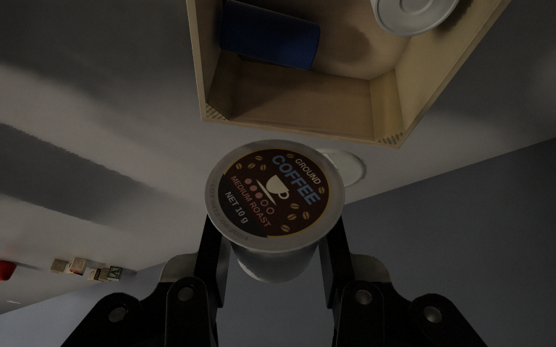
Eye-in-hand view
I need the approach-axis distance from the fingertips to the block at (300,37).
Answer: 10 cm.
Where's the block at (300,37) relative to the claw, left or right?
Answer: Right.
